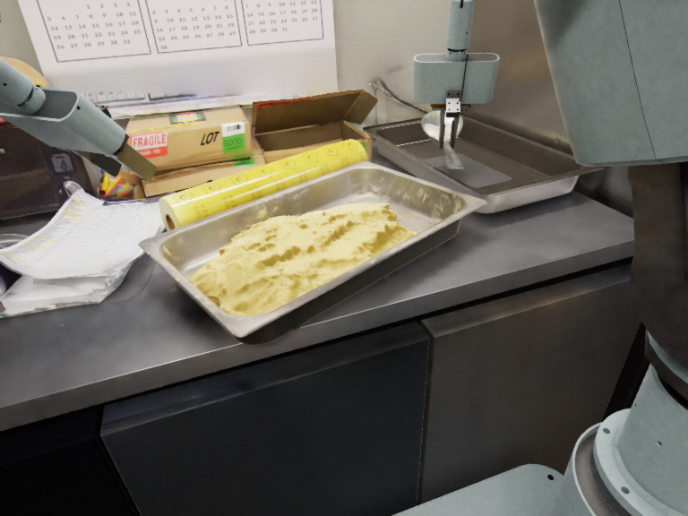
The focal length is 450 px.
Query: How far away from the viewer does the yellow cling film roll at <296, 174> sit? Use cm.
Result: Somewhere near 95 centimetres.
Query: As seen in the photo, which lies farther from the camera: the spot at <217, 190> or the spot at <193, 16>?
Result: My answer is the spot at <193, 16>.
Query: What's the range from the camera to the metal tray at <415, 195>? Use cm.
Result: The depth is 94 centimetres.
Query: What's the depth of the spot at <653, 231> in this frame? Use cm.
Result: Somewhere near 30 centimetres.
